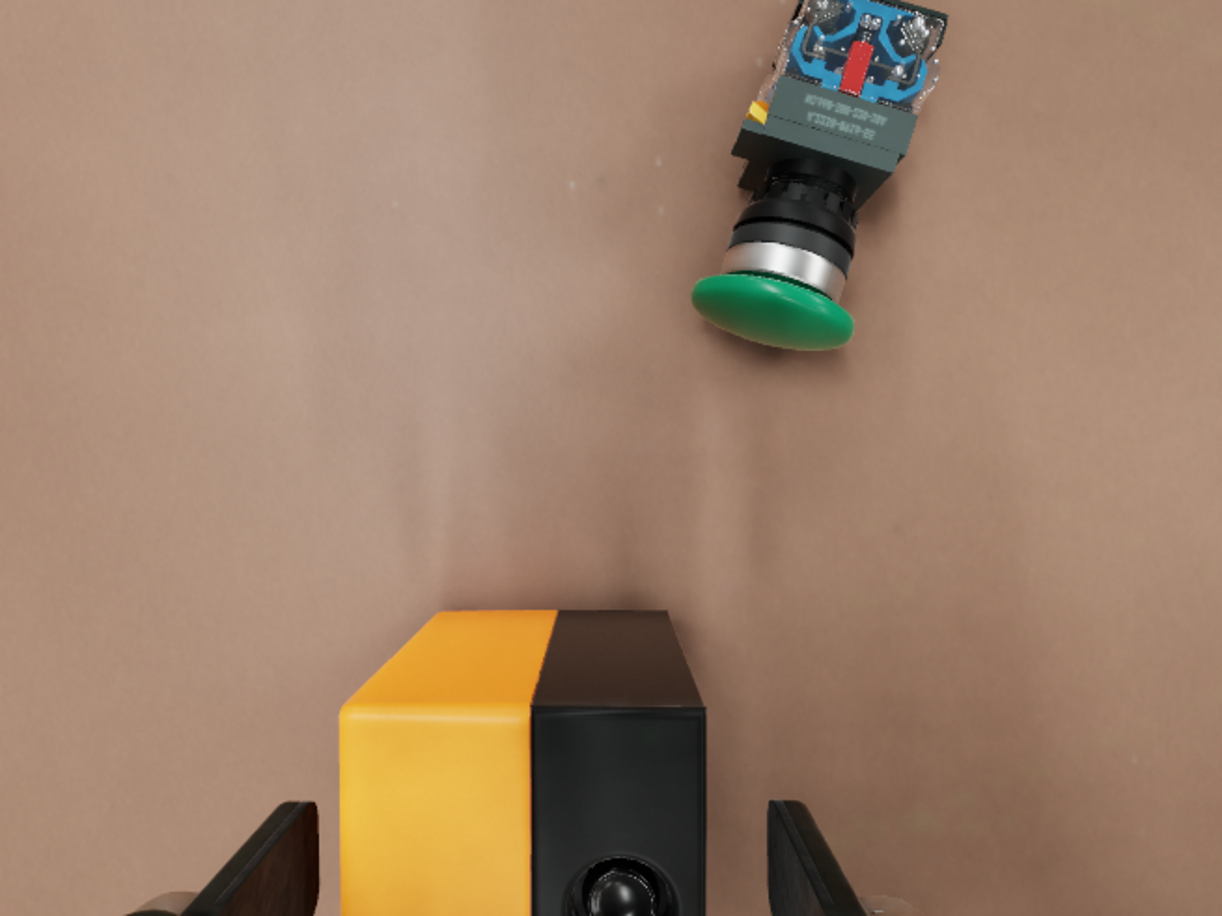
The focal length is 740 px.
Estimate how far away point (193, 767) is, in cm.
20.9
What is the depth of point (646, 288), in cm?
20.2
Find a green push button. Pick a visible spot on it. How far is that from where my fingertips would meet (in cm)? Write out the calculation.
Where the fingertips would meet: pixel (546, 816), depth: about 15.5 cm
Green push button: pixel (816, 124), depth: about 16.7 cm
Ahead = object depth - fingertip depth = 16.7 - 15.5 = 1.2 cm
Right of the fingertips: about 6.0 cm
Down from the fingertips: about -15.1 cm
Total distance = sqrt(ahead^2 + right^2 + down^2) = sqrt(1.2^2 + 6.0^2 + (-15.1)^2) = 16.3 cm
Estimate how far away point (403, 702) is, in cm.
12.9
